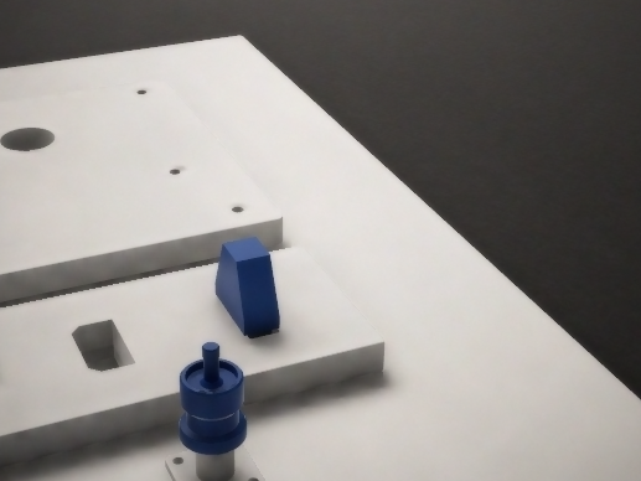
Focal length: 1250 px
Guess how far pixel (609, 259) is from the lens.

36.2 cm.

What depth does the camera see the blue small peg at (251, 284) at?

29.5 cm.

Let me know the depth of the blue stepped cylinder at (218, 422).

25.2 cm.

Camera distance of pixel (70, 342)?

29.4 cm.

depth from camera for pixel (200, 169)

37.4 cm.

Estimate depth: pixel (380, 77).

47.7 cm.

